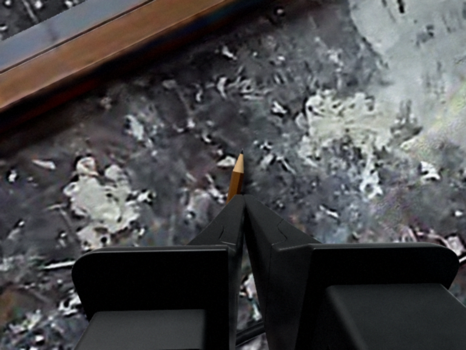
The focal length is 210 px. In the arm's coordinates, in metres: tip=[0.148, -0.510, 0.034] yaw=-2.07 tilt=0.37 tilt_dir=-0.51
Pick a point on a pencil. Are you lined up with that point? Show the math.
Pencil: at (234, 188)
Spot straight below the gripper: (240, 199)
Offset right in the picture ≈ -0.004 m
Offset up in the picture ≈ 0.008 m
Picture right, in the arm's axes = (cos(yaw), sin(yaw)) = (cos(-2.07), sin(-2.07)) = (-0.479, -0.878)
Picture up, in the arm's axes = (-sin(yaw), cos(yaw)) = (0.878, -0.479)
Move = offset right × picture right + offset up × picture up = -0.004 × (-0.479, -0.878) + 0.008 × (0.878, -0.479) = (0.009, 0.000) m
Goal = tip + move = (0.148, -0.510) + (0.009, 0.000) = (0.157, -0.510) m
Length of the move = √(0.009² + 0.000²) = 0.009 m
Lined up (within 0.02 m)? 0.009 < 0.02, so yes
